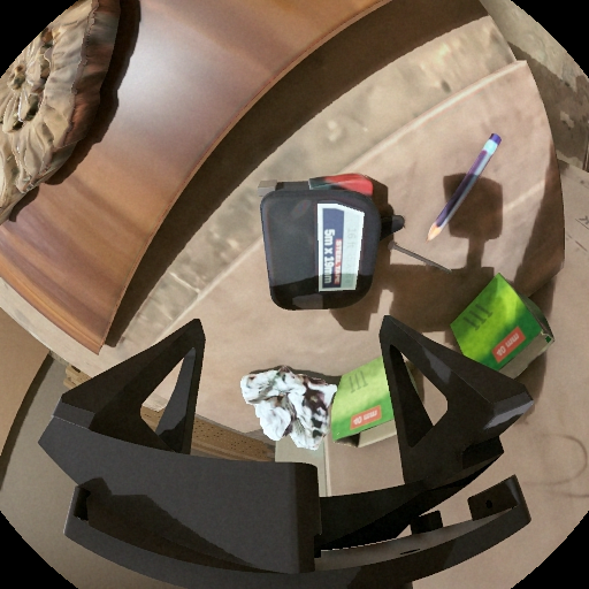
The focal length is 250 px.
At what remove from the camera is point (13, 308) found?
231 mm

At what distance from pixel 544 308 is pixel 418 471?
257 mm

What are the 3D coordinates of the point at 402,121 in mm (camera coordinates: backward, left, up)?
(-123, -68, 109)

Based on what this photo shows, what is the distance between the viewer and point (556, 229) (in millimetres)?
147

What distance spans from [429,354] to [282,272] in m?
0.097

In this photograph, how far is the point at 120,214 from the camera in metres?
0.128

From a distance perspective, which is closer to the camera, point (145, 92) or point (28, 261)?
point (145, 92)

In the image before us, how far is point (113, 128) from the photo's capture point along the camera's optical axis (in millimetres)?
91

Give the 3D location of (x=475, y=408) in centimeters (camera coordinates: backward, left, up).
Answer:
(-5.0, -4.8, -3.0)

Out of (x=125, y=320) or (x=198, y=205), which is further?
(x=125, y=320)

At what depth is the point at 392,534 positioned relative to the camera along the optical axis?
62 millimetres

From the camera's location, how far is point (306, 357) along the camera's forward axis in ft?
0.827

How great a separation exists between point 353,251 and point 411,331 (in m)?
0.063

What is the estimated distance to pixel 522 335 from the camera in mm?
142

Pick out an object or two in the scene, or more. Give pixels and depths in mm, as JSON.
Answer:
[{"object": "green nail box", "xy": [495, 327], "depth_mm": 172}, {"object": "pencil", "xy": [473, 177], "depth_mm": 125}, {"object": "black tape measure", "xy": [338, 237], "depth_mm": 134}, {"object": "crumpled paper", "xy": [273, 402], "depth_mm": 249}]

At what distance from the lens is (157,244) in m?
0.179

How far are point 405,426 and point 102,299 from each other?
24.2 cm

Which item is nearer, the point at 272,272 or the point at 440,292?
the point at 272,272
